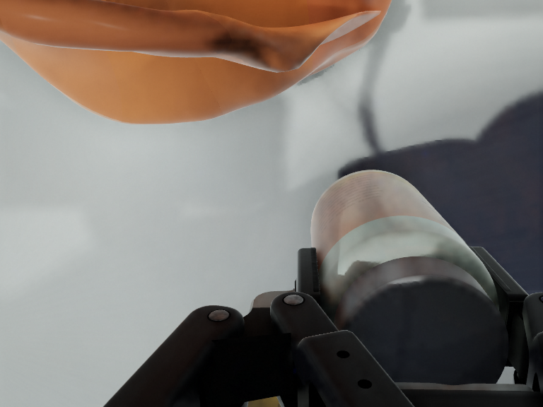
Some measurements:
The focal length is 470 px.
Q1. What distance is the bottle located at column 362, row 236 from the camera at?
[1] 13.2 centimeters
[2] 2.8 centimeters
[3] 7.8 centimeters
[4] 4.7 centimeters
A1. 1

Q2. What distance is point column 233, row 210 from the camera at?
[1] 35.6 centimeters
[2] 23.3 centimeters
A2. 2

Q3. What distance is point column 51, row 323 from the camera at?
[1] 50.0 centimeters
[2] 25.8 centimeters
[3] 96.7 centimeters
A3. 2

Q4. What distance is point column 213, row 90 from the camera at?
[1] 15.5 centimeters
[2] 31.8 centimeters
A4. 1

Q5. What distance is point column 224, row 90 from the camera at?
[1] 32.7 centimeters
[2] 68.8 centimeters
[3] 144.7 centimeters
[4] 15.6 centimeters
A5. 4

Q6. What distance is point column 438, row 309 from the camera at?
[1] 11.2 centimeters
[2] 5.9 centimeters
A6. 1

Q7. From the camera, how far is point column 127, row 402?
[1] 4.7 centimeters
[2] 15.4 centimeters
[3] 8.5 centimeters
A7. 3

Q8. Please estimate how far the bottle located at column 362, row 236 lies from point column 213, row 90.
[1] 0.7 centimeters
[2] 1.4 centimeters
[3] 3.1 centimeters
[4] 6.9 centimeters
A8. 4

